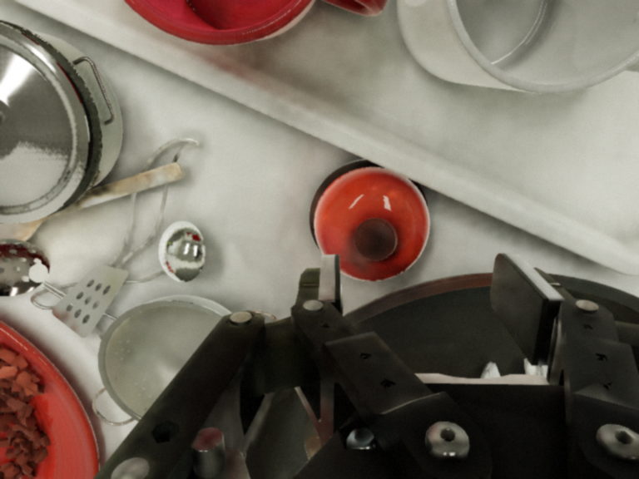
In this picture, how far from the camera is the small steel ladle at (x=174, y=250) (meters)? 0.264 meters
Pick the farther one: pixel (x=507, y=290) or the wire handled utensil at (x=111, y=274). The wire handled utensil at (x=111, y=274)
Work out whether the steel slotted spoon at (x=24, y=288) or pixel (x=277, y=367) is the more distant one. The steel slotted spoon at (x=24, y=288)
